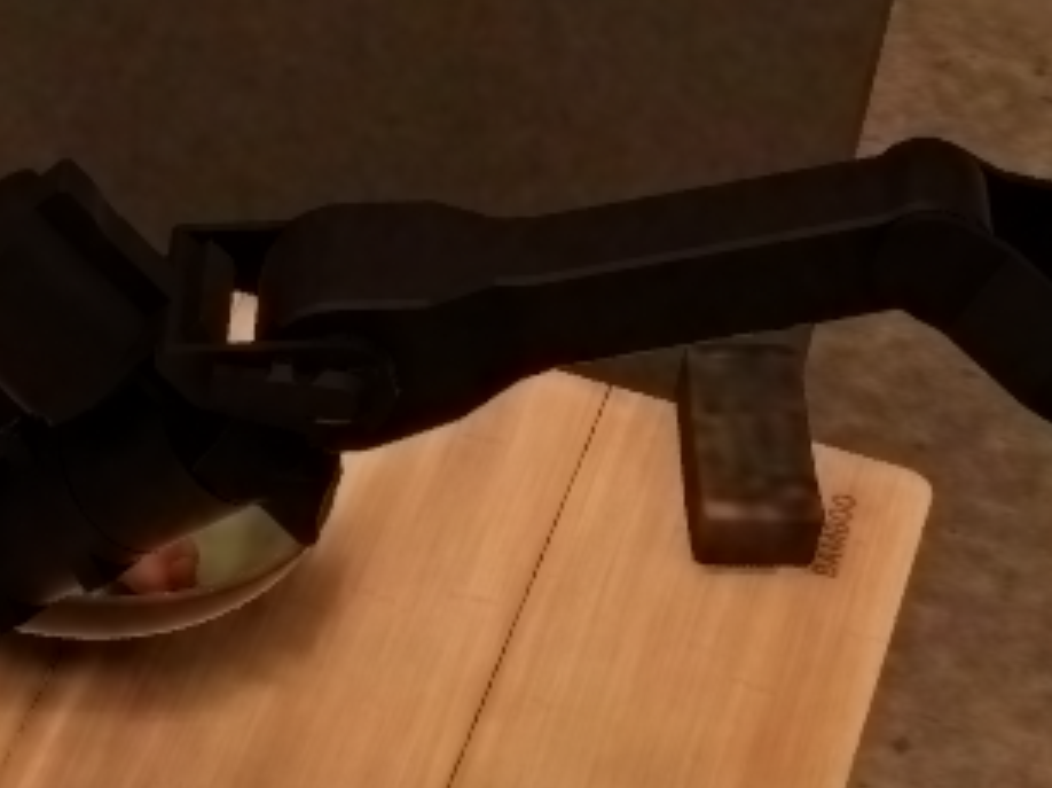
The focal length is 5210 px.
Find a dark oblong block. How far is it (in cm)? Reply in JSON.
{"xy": [751, 514], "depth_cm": 207.4}
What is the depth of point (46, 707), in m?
1.953
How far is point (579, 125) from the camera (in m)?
2.508
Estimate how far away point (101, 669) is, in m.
1.977
